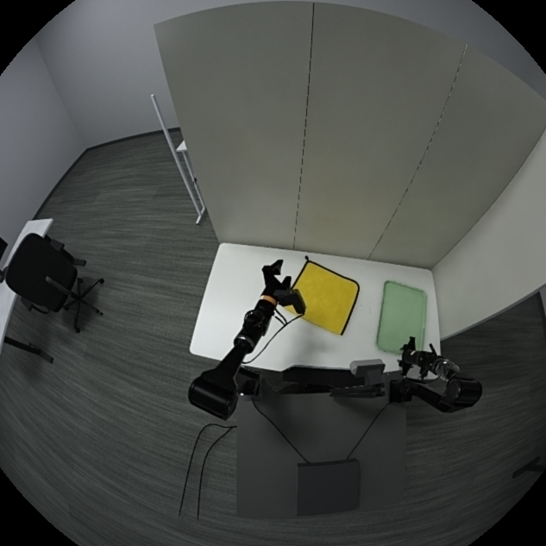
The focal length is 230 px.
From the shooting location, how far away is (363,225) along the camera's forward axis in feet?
3.024

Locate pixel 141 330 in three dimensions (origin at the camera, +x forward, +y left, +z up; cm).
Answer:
(174.8, 113.7, -50.2)

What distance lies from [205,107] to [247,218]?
54.4 cm

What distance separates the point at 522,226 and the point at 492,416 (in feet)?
6.833

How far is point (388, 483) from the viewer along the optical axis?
1.973ft

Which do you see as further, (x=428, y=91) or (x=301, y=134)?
(x=301, y=134)

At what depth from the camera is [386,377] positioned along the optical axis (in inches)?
33.15

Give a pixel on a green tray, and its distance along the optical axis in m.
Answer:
(411, 303), 1.012 m

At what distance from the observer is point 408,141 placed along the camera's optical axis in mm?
537

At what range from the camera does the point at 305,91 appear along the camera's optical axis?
1.591 feet

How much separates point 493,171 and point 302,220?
0.824 meters

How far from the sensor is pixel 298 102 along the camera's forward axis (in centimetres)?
52.0

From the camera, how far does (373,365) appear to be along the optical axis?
0.436 metres

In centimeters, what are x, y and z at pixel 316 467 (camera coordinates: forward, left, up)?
(64.1, -16.1, -72.9)

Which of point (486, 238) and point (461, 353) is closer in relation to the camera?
point (486, 238)

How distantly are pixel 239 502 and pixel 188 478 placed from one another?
0.982 m

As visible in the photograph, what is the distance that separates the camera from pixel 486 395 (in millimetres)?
1286

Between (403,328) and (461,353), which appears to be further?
(461,353)

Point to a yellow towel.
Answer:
[333,298]
